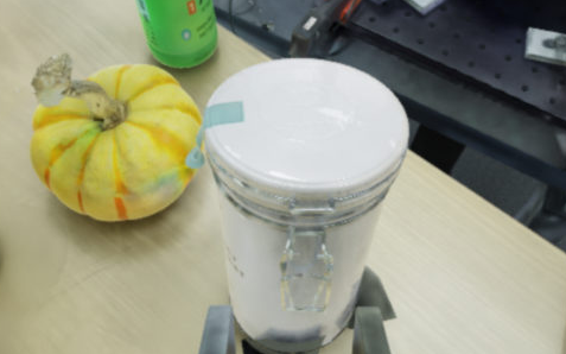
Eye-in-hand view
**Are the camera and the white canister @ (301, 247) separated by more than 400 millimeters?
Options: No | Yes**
No

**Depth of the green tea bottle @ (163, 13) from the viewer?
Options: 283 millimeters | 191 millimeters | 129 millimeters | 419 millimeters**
419 millimeters

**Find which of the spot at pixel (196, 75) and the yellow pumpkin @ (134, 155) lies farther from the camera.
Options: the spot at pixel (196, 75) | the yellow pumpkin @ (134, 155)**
the spot at pixel (196, 75)

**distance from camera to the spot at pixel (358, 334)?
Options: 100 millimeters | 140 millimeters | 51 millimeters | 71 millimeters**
140 millimeters

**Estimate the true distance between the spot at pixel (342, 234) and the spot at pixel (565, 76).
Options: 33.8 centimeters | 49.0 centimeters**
33.8 centimeters

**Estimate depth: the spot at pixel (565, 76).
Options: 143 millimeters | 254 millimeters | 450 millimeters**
450 millimeters

